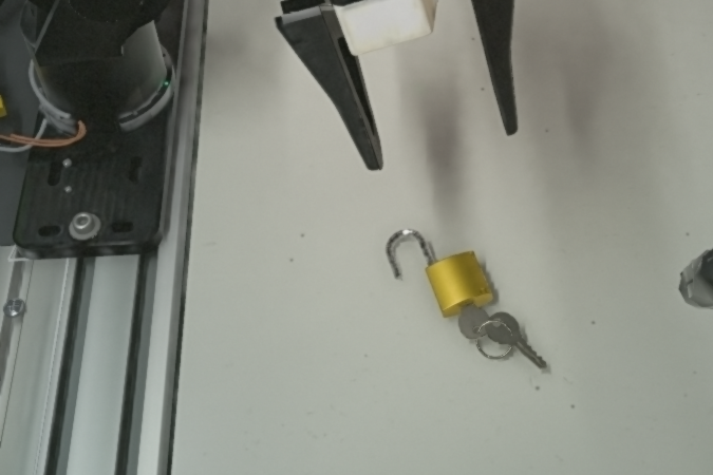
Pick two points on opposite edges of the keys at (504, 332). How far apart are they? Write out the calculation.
True size: about 2.0 cm
Edge pixels: (498, 358), (510, 314)
Apparent size = sqrt((510 - 498)^2 + (358 - 314)^2) = 46 px
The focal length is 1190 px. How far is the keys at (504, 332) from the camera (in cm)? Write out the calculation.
Distance from the camera = focal length * true size / apparent size = 1190 * 2.0 / 46 = 51.7 cm
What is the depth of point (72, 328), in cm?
55.5
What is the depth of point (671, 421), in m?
0.505
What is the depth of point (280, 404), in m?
0.517
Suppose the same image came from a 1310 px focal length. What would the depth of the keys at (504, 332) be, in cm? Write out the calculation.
Distance from the camera = focal length * true size / apparent size = 1310 * 2.0 / 46 = 57.0 cm
